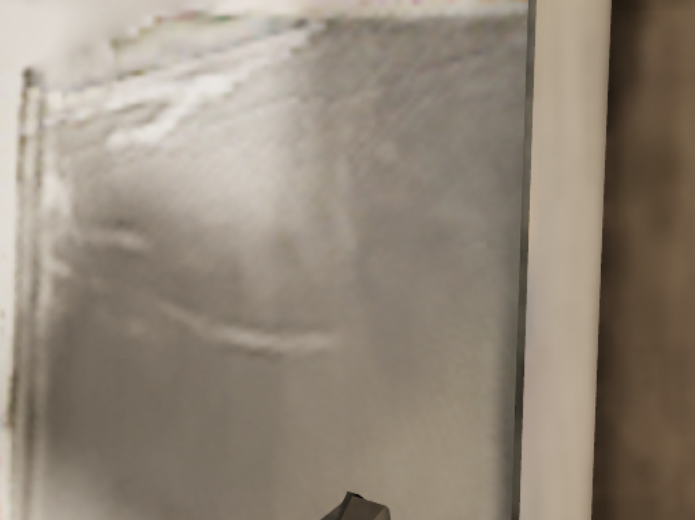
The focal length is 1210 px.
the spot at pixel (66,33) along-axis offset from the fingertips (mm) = 109
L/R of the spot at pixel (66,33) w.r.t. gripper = left
